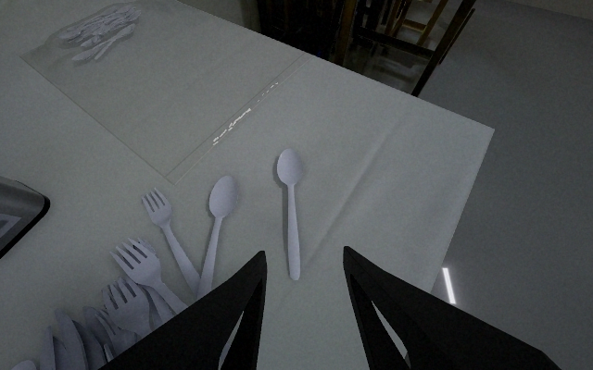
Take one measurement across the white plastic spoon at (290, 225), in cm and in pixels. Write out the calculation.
Real span ≈ 14.0 cm
Endpoints: (290, 149), (290, 269)
Apparent span = 269 − 149 = 120 px
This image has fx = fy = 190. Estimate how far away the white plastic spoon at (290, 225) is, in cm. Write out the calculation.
Distance from the camera = focal length × real span / apparent span = 190 × 14.0 / 120 = 22.2 cm
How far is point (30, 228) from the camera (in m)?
0.215
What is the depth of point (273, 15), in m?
1.407
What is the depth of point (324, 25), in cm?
124.7
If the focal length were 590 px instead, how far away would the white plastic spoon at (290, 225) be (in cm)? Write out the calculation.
Distance from the camera = focal length × real span / apparent span = 590 × 14.0 / 120 = 68.8 cm
